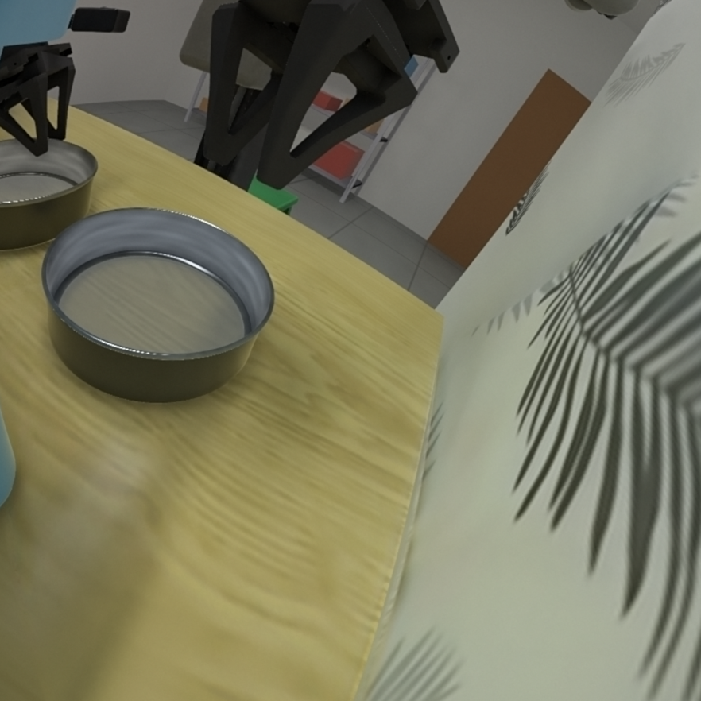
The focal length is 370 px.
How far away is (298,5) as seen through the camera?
0.102 metres

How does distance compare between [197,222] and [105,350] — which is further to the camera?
[197,222]

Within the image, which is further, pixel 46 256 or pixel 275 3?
pixel 46 256

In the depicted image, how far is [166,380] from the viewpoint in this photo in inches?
6.80

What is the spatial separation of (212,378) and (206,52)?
54.5cm

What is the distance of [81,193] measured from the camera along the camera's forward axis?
0.224 metres

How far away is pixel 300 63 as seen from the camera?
0.105m

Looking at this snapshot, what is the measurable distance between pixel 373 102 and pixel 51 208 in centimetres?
23.6

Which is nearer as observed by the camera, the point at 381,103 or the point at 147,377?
the point at 381,103

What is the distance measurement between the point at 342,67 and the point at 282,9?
3.9cm

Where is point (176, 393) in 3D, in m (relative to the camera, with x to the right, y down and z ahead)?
(-0.093, 0.023, 0.184)

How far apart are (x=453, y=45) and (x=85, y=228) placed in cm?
23.9

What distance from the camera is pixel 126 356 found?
153mm

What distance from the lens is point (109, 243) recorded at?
0.228m

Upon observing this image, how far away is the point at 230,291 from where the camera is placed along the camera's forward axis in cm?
27.3

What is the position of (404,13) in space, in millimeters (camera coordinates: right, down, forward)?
(23, -140, 110)

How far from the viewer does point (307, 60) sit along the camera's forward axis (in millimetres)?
102

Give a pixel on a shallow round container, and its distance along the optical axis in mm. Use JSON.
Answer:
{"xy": [171, 275], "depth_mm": 255}
